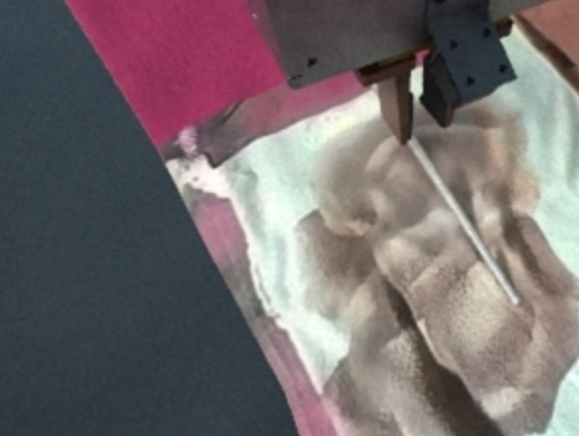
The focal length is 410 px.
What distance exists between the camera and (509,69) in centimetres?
14.7

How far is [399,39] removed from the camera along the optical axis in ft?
0.521

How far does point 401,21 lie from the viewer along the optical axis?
15.2 centimetres

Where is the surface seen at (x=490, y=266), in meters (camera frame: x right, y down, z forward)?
(0.117, 0.019, 0.205)

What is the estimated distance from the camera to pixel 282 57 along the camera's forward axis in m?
0.154

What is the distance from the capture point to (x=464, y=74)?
0.148 meters

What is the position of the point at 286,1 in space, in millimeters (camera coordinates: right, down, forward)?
(4, -74, 136)

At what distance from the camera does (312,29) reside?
0.147m

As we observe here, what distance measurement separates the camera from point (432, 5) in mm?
146

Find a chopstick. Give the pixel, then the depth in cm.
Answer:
[499,274], 20.1 cm

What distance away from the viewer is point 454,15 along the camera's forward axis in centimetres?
15.1
